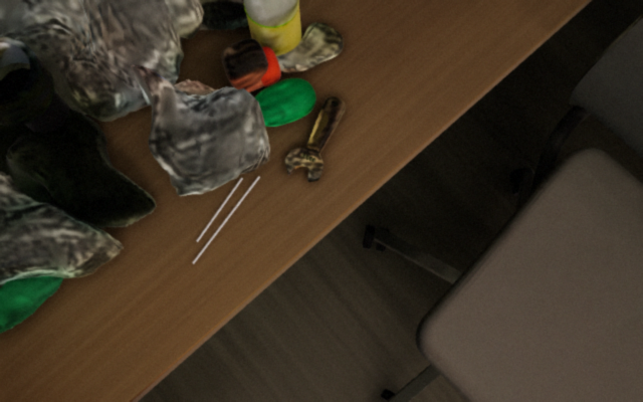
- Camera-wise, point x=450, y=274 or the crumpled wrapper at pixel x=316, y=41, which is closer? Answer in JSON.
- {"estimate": "crumpled wrapper at pixel x=316, y=41"}
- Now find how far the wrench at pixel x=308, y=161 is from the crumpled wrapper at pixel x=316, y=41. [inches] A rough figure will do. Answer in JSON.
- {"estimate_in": 7}
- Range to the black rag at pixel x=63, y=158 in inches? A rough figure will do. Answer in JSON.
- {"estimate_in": 33}
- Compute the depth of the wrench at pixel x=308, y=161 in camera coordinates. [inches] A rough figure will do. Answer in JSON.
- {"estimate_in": 35}
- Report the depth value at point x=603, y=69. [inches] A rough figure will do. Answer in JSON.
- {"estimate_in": 38}
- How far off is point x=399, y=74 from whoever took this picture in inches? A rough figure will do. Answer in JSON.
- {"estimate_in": 36}
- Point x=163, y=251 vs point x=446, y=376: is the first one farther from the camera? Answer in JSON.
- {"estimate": false}
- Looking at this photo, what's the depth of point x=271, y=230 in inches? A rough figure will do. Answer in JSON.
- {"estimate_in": 34}
